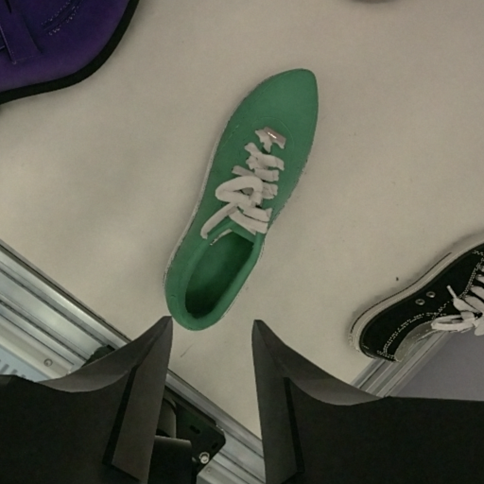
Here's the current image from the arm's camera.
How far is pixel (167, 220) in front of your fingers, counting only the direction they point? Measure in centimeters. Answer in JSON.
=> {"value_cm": 18.6}
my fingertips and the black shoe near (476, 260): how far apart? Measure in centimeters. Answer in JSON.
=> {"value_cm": 38.5}
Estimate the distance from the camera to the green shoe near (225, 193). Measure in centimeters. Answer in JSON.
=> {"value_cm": 23.7}
